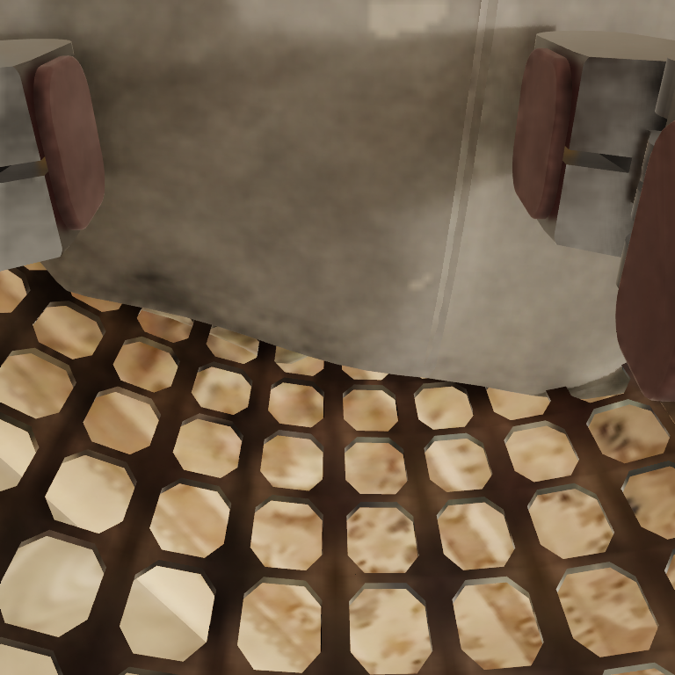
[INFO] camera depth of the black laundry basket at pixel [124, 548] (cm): 16.4
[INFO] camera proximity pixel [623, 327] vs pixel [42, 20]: pixel [623, 327]
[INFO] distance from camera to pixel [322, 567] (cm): 17.6
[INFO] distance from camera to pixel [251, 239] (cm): 19.4
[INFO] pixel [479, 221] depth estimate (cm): 18.8
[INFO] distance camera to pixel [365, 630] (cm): 54.8
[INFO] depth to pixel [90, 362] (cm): 20.3
